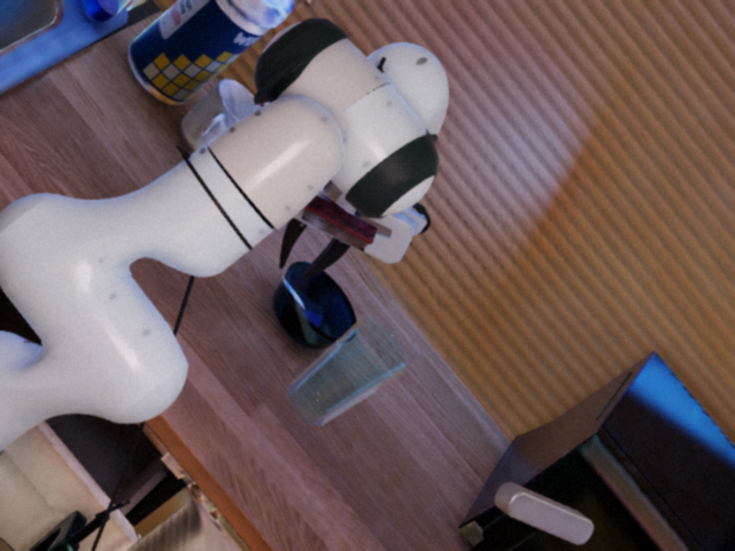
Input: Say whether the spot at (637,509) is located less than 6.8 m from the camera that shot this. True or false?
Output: True
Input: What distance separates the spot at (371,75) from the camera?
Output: 2.74 m
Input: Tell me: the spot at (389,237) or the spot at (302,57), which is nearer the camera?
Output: The spot at (302,57)
